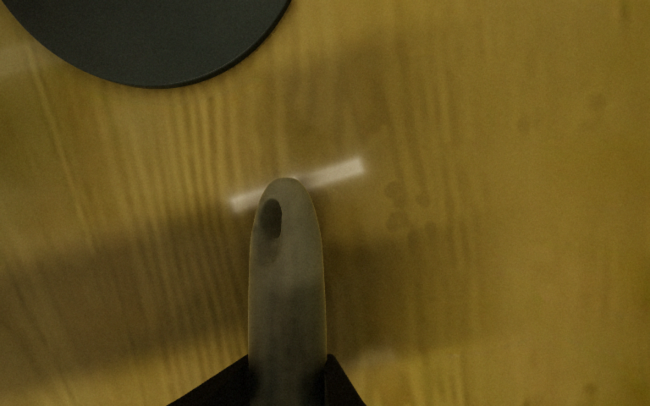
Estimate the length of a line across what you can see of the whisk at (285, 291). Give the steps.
Actual span: about 2.4 cm
Edges: (248, 291), (324, 291)
Apparent span = 324 - 248 = 76 px
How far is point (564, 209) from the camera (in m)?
0.109
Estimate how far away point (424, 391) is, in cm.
12.1
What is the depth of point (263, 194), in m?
0.074
